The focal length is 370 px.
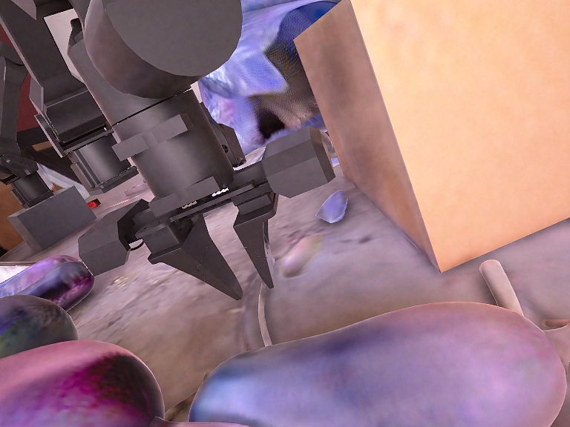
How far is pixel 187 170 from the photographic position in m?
0.233

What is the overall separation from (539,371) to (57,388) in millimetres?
156

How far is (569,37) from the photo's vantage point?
20.0 centimetres

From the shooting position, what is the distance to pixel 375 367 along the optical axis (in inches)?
5.05

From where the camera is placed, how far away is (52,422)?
117mm

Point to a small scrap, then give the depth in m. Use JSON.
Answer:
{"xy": [326, 210], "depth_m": 0.387}

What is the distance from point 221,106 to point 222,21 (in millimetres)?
485

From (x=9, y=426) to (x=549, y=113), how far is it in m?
0.283

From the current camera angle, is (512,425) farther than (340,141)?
No

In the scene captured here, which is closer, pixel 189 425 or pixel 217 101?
pixel 189 425

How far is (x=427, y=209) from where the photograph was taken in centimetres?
22.8

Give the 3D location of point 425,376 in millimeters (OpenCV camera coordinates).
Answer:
(45, 52, 120)

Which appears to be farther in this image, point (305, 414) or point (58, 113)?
point (58, 113)

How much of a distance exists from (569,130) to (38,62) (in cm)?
52.1

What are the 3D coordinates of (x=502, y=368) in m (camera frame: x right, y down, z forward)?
(0.068, 0.048, 0.117)

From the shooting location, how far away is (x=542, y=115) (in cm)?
21.4

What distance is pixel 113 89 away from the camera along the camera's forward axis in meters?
0.213

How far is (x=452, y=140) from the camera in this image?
214 mm
